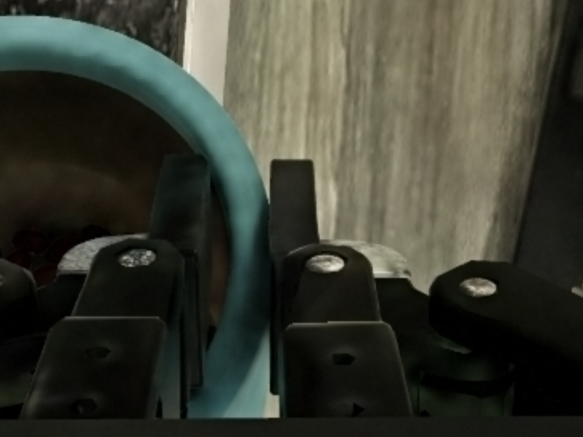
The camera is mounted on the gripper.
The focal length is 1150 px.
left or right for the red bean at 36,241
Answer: Left.
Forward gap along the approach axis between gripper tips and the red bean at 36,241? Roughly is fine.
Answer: Around 5 centimetres.
